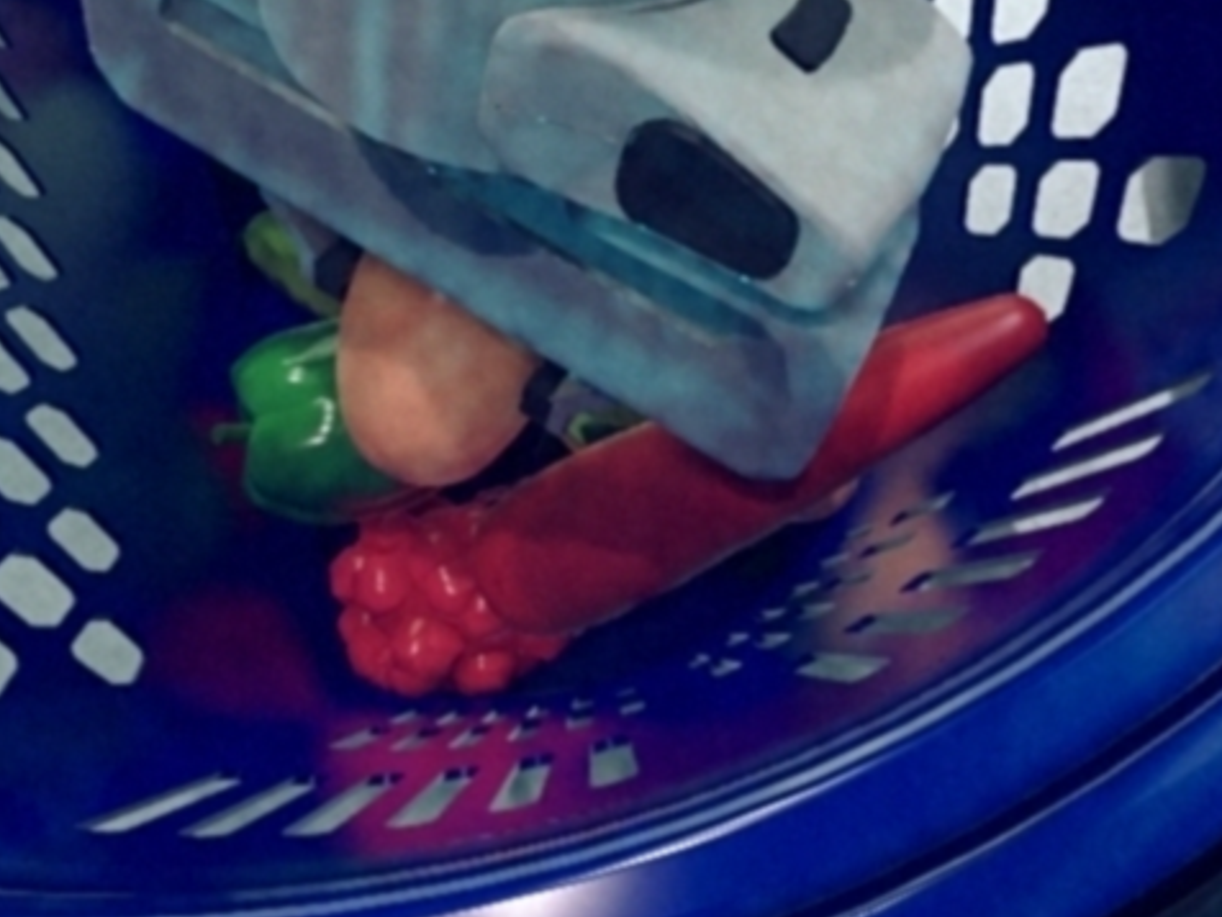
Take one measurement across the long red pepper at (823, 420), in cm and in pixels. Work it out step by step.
True size ≈ 18.3 cm
Opposite edges: (479, 593), (1044, 310)
Size in pixels = sqrt((1044 - 479)^2 + (593 - 310)^2) = 632 px
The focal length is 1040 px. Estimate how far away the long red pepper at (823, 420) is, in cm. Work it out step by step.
Depth = focal length * true size / size in pixels = 1040 * 18.3 / 632 = 30.1 cm
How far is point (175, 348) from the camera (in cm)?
36.5
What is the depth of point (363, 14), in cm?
15.7
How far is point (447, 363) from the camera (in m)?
0.273
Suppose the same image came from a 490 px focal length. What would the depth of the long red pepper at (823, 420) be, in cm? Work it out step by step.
Depth = focal length * true size / size in pixels = 490 * 18.3 / 632 = 14.2 cm
